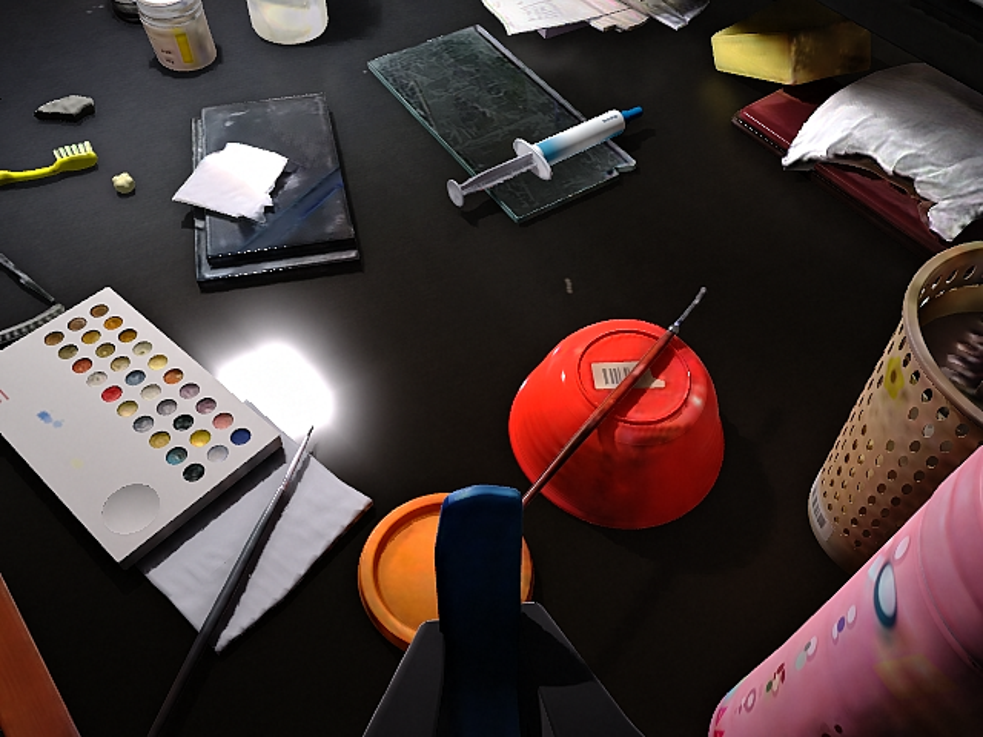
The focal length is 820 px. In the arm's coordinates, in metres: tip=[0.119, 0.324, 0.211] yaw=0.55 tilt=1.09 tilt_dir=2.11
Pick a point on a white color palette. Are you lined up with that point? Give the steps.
White color palette: at (94, 444)
Going straight down, the gripper lands: below the image
Gap right in the image ≈ -0.176 m
Gap up in the image ≈ 0.186 m
Image right, in the arm's axes = (cos(yaw), sin(yaw)) = (cos(0.55), sin(0.55)) = (0.853, 0.523)
Image up, in the arm's axes = (-sin(yaw), cos(yaw)) = (-0.523, 0.853)
Move = gap right × image right + gap up × image up = -0.176 × (0.853, 0.523) + 0.186 × (-0.523, 0.853) = (-0.247, 0.067) m
Target = tip + move = (0.119, 0.324) + (-0.247, 0.067) = (-0.128, 0.391) m
Distance to move = √((-0.247)² + 0.067²) = 0.256 m
Lined up (within 0.02 m)? 0.256 ≥ 0.02, so no
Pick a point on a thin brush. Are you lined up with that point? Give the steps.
Thin brush: at (590, 421)
Going straight down, the gripper lands: below the image
Gap right in the image ≈ 0.064 m
Gap up in the image ≈ 0.161 m
Image right, in the arm's axes = (cos(yaw), sin(yaw)) = (cos(0.55), sin(0.55)) = (0.853, 0.523)
Image up, in the arm's axes = (-sin(yaw), cos(yaw)) = (-0.523, 0.853)
Move = gap right × image right + gap up × image up = 0.064 × (0.853, 0.523) + 0.161 × (-0.523, 0.853) = (-0.030, 0.171) m
Target = tip + move = (0.119, 0.324) + (-0.030, 0.171) = (0.089, 0.495) m
Distance to move = √((-0.030)² + 0.171²) = 0.174 m
Lined up (within 0.02 m)? 0.174 ≥ 0.02, so no
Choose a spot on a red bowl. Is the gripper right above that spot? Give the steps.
Red bowl: at (639, 436)
Going straight down, the gripper lands: below the image
Gap right in the image ≈ 0.087 m
Gap up in the image ≈ 0.158 m
Image right, in the arm's axes = (cos(yaw), sin(yaw)) = (cos(0.55), sin(0.55)) = (0.853, 0.523)
Image up, in the arm's axes = (-sin(yaw), cos(yaw)) = (-0.523, 0.853)
Move = gap right × image right + gap up × image up = 0.087 × (0.853, 0.523) + 0.158 × (-0.523, 0.853) = (-0.008, 0.180) m
Target = tip + move = (0.119, 0.324) + (-0.008, 0.180) = (0.111, 0.504) m
Distance to move = √((-0.008)² + 0.180²) = 0.180 m
Lined up (within 0.02 m)? 0.180 ≥ 0.02, so no
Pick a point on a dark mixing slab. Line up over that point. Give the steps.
Dark mixing slab: at (304, 189)
Going straight down, the gripper lands: below the image
Gap right in the image ≈ -0.086 m
Gap up in the image ≈ 0.369 m
Image right, in the arm's axes = (cos(yaw), sin(yaw)) = (cos(0.55), sin(0.55)) = (0.853, 0.523)
Image up, in the arm's axes = (-sin(yaw), cos(yaw)) = (-0.523, 0.853)
Move = gap right × image right + gap up × image up = -0.086 × (0.853, 0.523) + 0.369 × (-0.523, 0.853) = (-0.266, 0.270) m
Target = tip + move = (0.119, 0.324) + (-0.266, 0.270) = (-0.147, 0.594) m
Distance to move = √((-0.266)² + 0.270²) = 0.379 m
Already lined up (within 0.02 m)? 0.379 ≥ 0.02, so no
